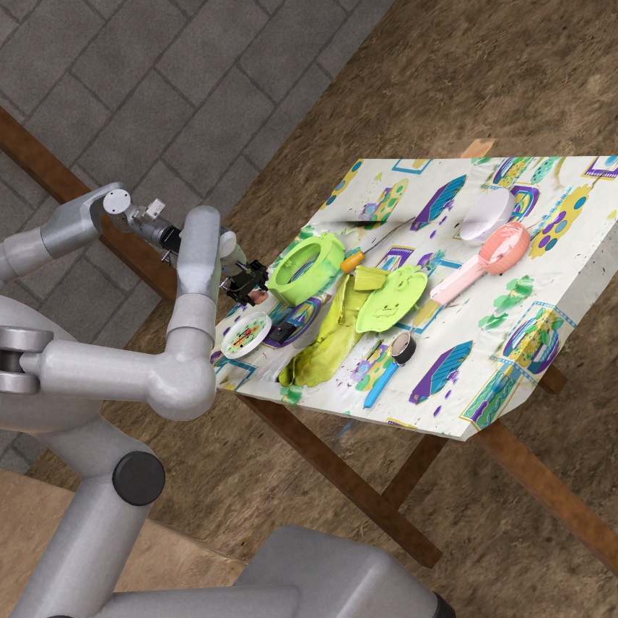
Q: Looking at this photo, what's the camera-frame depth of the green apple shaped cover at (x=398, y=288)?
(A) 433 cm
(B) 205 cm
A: (A)
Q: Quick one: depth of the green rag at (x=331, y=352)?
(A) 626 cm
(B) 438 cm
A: (B)
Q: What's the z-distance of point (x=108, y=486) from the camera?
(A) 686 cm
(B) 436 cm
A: (B)
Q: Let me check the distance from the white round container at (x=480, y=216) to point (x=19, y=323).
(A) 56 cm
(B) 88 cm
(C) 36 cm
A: (B)
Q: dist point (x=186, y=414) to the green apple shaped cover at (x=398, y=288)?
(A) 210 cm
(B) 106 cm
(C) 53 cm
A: (C)
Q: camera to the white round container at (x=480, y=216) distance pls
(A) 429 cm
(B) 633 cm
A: (A)
